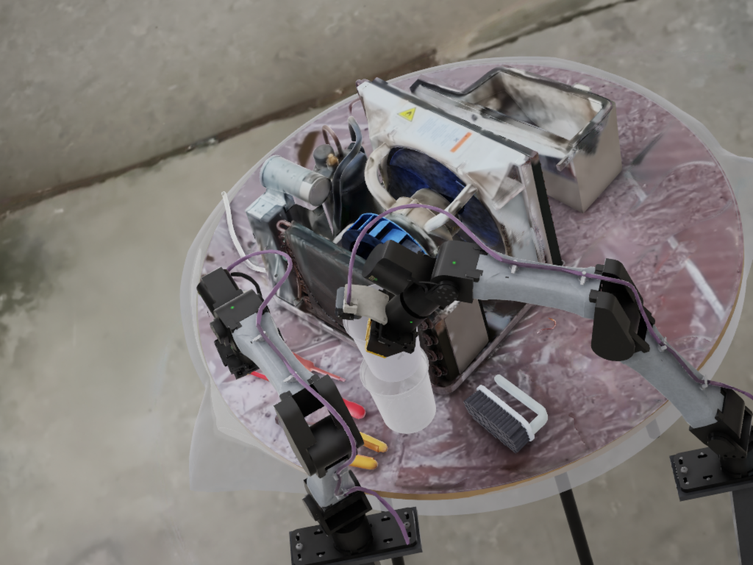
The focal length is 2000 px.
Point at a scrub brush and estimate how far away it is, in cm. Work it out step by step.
Location: (487, 410)
Edge pixels: (489, 432), (521, 390)
Size in the image = sqrt((521 - 489)^2 + (432 - 390)^2) = 53 px
Real size ≈ 8.7 cm
Depth = focal length * real size / size in the image = 2000 * 8.7 / 53 = 328.3 cm
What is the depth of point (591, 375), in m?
3.308
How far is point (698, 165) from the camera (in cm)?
355.2
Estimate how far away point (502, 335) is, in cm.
338.6
